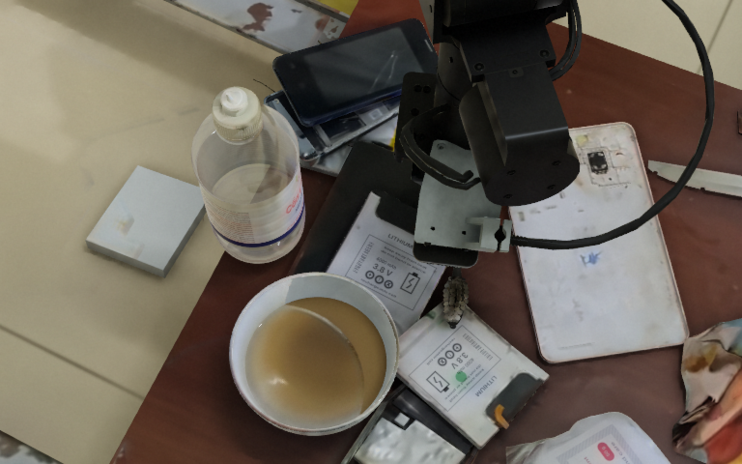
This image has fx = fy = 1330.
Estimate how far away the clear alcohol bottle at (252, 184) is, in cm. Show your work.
Actual span ≈ 6.6 cm
Opposite edges: (202, 195), (301, 175)
Span in the image = √((301 − 202)² + (195 − 175)²) = 101 px
Depth = focal length × actual span / span in the image = 1330 × 6.6 / 101 = 86.9 cm
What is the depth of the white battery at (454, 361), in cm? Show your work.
Actual span ≈ 9.4 cm
Opposite edges: (412, 325), (516, 414)
Span in the image = √((516 − 412)² + (414 − 325)²) = 137 px
Depth = focal length × actual span / span in the image = 1330 × 9.4 / 137 = 91.3 cm
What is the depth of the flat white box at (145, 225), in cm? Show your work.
Actual span ≈ 8.2 cm
Opposite edges: (123, 261), (175, 178)
Span in the image = √((175 − 123)² + (261 − 178)²) = 98 px
Depth = focal length × actual span / span in the image = 1330 × 8.2 / 98 = 111.3 cm
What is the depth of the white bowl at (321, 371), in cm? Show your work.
Actual span ≈ 11.0 cm
Opposite edges: (256, 411), (373, 293)
Span in the image = √((373 − 256)² + (411 − 293)²) = 166 px
Depth = focal length × actual span / span in the image = 1330 × 11.0 / 166 = 88.1 cm
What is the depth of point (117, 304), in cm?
108.5
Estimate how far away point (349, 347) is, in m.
0.896
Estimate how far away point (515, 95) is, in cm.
73.9
